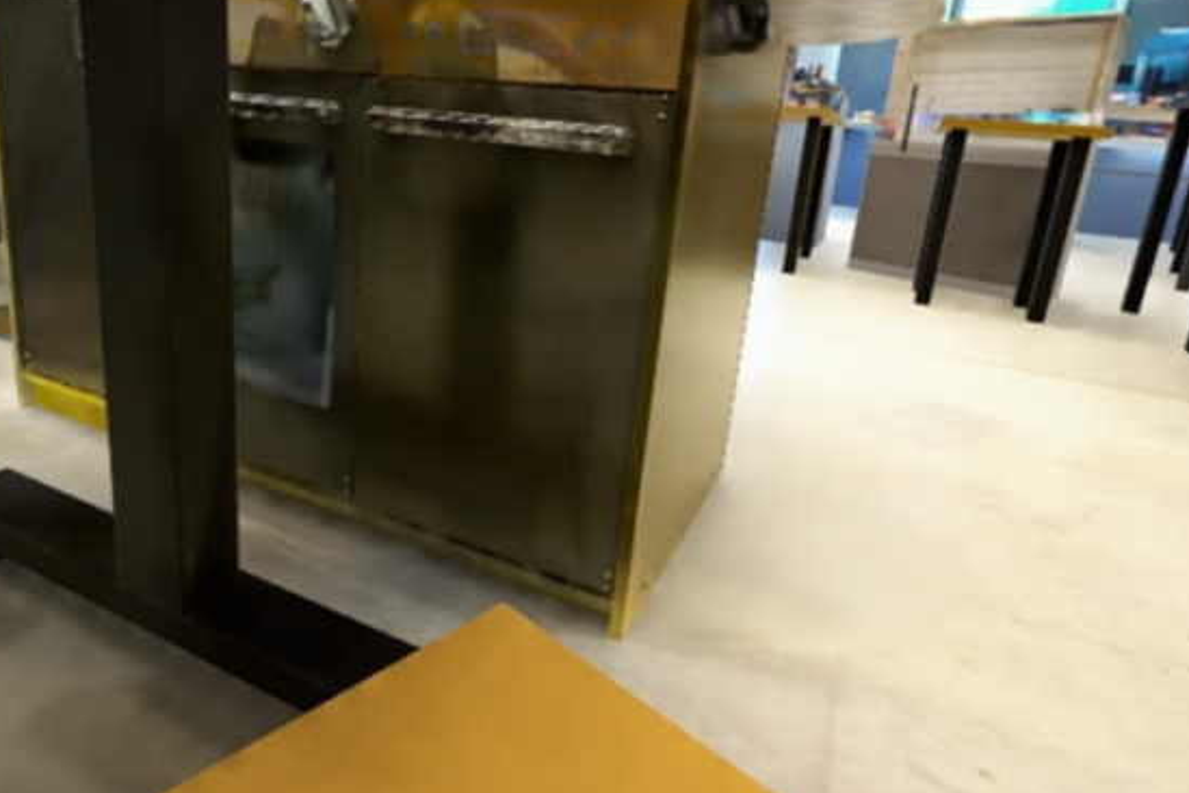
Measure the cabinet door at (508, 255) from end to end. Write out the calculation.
Physical size ~ 42.4 cm
Edge pixels: (491, 550), (519, 86)
Size in the image = sqrt((519 - 491)**2 + (550 - 86)**2) = 465 px
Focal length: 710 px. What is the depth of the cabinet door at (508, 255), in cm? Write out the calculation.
Depth = focal length * physical size / size in the image = 710 * 42.4 / 465 = 64.7 cm
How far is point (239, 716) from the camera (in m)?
0.516
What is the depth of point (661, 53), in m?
0.531
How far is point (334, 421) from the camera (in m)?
0.748
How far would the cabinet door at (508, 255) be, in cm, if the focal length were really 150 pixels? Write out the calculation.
Depth = focal length * physical size / size in the image = 150 * 42.4 / 465 = 13.7 cm
